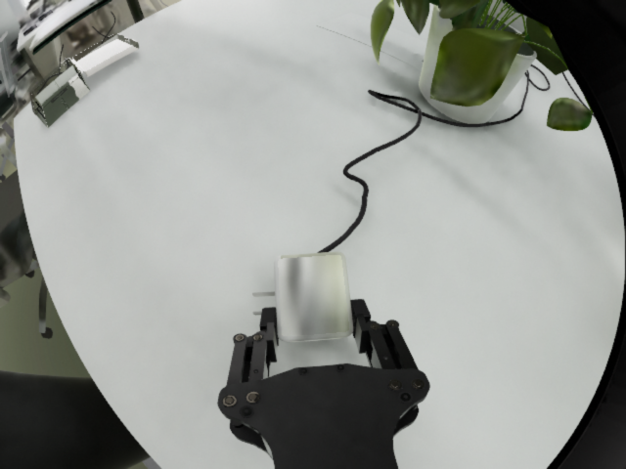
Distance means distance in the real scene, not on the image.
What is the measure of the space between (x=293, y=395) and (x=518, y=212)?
0.987 ft

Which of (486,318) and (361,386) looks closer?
(361,386)

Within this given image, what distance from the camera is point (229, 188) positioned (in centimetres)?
26.3

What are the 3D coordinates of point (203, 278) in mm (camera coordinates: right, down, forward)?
(-93, 38, 226)

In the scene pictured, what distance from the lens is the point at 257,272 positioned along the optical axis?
0.23 meters

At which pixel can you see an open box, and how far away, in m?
(42, 99), 0.355 m

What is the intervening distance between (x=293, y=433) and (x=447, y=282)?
7.53 inches

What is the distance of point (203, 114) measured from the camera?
309 millimetres

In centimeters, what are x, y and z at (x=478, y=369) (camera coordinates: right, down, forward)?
(14.2, 11.6, 19.4)

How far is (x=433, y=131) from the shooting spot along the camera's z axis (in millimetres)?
303

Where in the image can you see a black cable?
(365, 185)

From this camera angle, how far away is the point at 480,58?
0.557 feet

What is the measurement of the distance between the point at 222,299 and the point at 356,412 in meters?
0.16

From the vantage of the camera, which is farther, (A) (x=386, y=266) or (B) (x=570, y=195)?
(B) (x=570, y=195)

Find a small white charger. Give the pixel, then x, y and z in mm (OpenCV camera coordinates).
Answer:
(314, 285), at (1, 31, 168)

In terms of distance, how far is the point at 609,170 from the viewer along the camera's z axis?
1.012 feet

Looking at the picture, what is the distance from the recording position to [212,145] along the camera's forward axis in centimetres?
28.7

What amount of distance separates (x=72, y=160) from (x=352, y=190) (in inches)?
14.95

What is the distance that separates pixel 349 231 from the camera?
20.4 cm

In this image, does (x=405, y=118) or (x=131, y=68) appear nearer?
(x=405, y=118)
